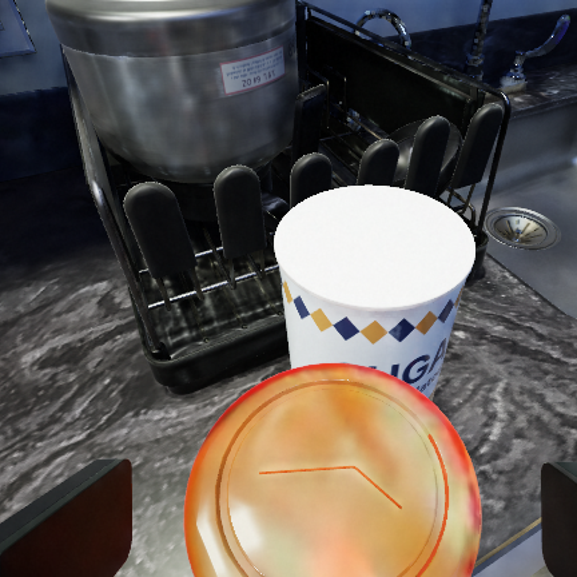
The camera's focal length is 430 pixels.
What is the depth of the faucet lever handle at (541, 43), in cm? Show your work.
Actual size ≈ 12.2 cm
Opposite edges: (515, 64), (570, 22)
Apparent size = sqrt((570 - 515)^2 + (64 - 22)^2) = 69 px
Distance from the camera = focal length * actual size / apparent size = 430 * 12.2 / 69 = 76.0 cm
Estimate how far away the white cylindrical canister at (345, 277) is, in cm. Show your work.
Actual size ≈ 6.7 cm
Opposite edges: (277, 262), (459, 304)
Apparent size = sqrt((459 - 277)^2 + (304 - 262)^2) = 187 px
Distance from the camera = focal length * actual size / apparent size = 430 * 6.7 / 187 = 15.4 cm
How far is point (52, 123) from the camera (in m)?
0.536
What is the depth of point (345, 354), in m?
0.158
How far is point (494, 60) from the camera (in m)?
0.799
